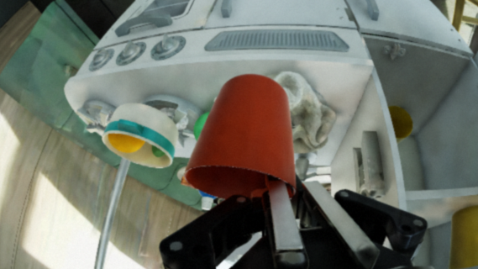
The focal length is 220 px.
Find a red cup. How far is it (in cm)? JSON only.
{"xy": [262, 145], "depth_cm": 12.4}
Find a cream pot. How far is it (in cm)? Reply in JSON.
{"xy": [140, 118], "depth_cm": 29.4}
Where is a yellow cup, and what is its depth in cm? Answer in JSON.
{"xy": [464, 225], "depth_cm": 17.6}
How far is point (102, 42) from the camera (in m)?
0.37
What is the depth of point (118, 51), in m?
0.33
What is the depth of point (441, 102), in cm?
34.8
